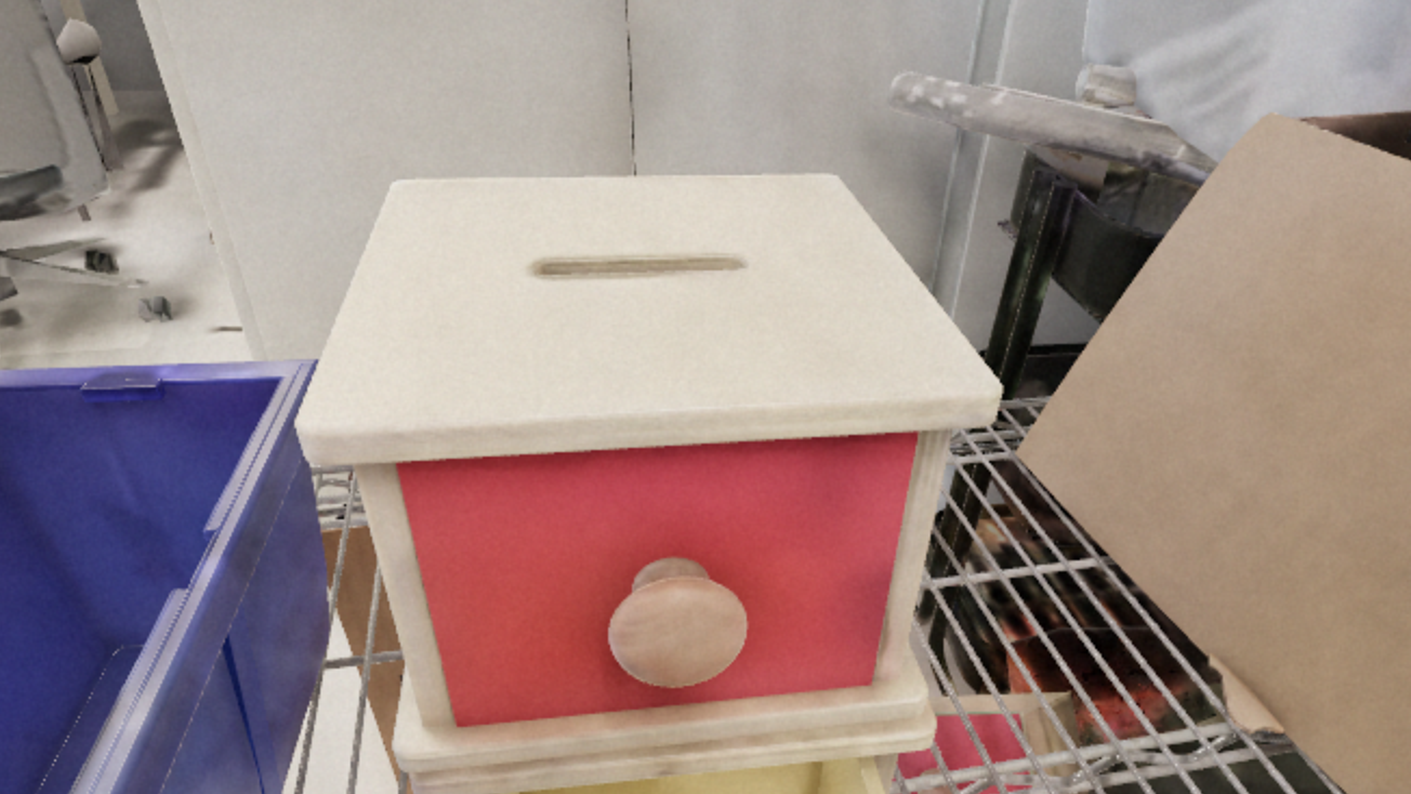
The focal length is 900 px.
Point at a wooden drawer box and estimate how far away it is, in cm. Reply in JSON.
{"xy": [693, 541], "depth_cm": 21.6}
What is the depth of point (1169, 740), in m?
0.402
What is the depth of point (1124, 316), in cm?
51.3
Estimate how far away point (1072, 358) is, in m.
1.190
